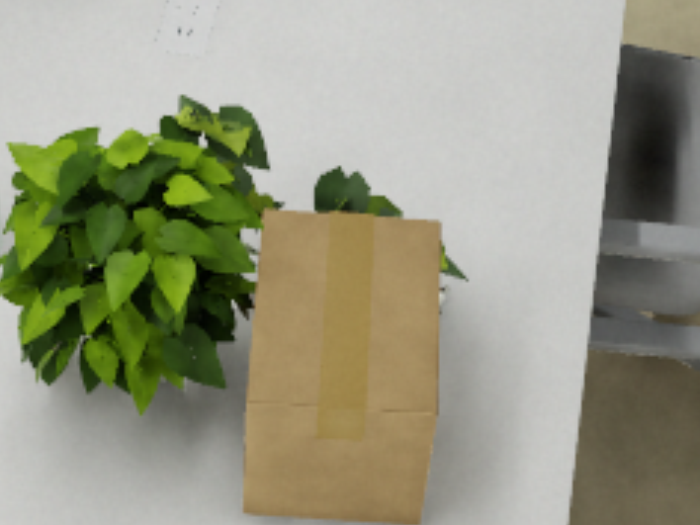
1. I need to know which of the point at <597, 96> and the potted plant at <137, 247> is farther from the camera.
The point at <597, 96> is farther.
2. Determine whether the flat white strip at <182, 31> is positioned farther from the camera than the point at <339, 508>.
Yes
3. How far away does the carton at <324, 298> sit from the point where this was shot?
Roughly 2.3 meters.
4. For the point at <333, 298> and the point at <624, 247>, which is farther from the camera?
Probably the point at <624, 247>.
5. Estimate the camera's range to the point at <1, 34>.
Its depth is about 2.8 meters.
